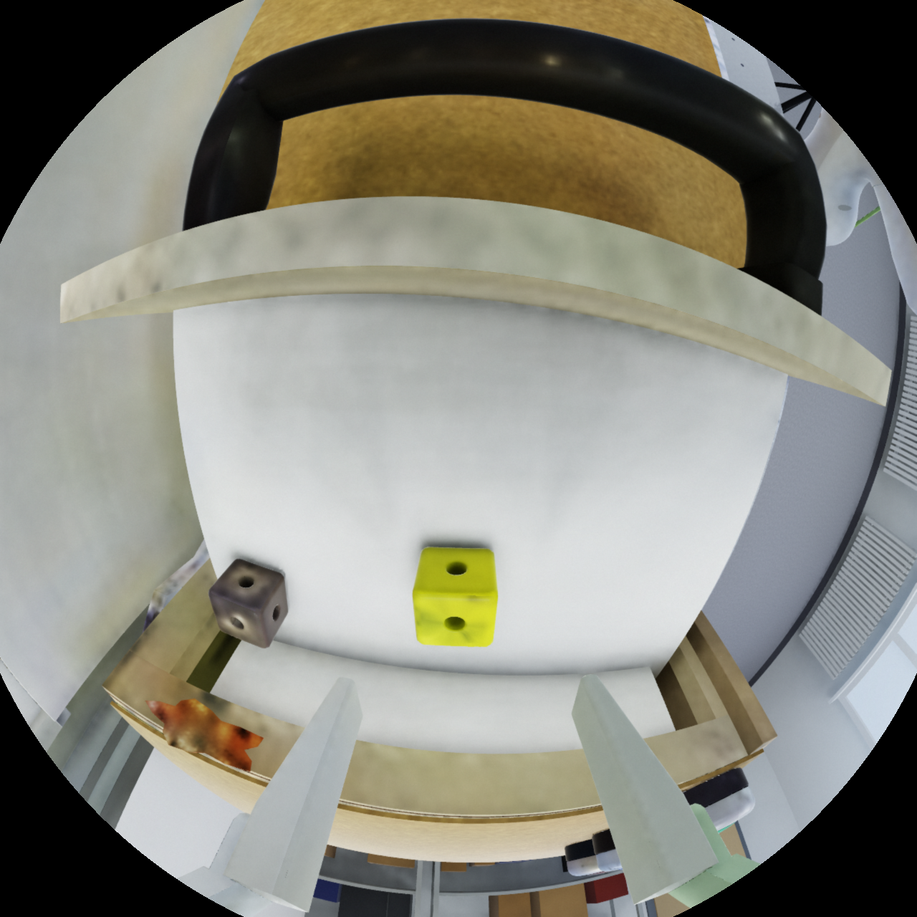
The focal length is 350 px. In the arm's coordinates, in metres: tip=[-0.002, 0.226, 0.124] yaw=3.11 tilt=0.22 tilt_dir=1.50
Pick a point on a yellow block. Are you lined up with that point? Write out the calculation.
Yellow block: pixel (454, 584)
Where the gripper would land: (466, 598)
Offset right in the image ≈ -0.005 m
Offset up in the image ≈ 0.002 m
Image right, in the arm's axes = (cos(yaw), sin(yaw)) = (cos(3.11), sin(3.11)) = (-1.000, 0.032)
Image up, in the arm's axes = (-sin(yaw), cos(yaw)) = (-0.032, -1.000)
Move = offset right × image right + offset up × image up = -0.005 × (-1.000, 0.032) + 0.002 × (-0.032, -1.000) = (0.005, -0.002) m
New position = tip + move = (-0.002, 0.226) + (0.005, -0.002) = (0.003, 0.224) m
Distance to move = √(0.005² + (-0.002)²) = 0.005 m
Lined up (within 0.02 m)? 0.005 < 0.02, so yes
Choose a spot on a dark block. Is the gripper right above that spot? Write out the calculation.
Dark block: pixel (262, 595)
Where the gripper would land: (466, 598)
Offset right in the image ≈ -0.105 m
Offset up in the image ≈ -0.023 m
Image right, in the arm's axes = (cos(yaw), sin(yaw)) = (cos(3.11), sin(3.11)) = (-1.000, 0.032)
Image up, in the arm's axes = (-sin(yaw), cos(yaw)) = (-0.032, -1.000)
Move = offset right × image right + offset up × image up = -0.105 × (-1.000, 0.032) + (-0.023) × (-0.032, -1.000) = (0.106, 0.020) m
New position = tip + move = (-0.002, 0.226) + (0.106, 0.020) = (0.104, 0.246) m
Distance to move = √(0.106² + 0.020²) = 0.108 m
Lined up (within 0.02 m)? 0.108 ≥ 0.02, so no
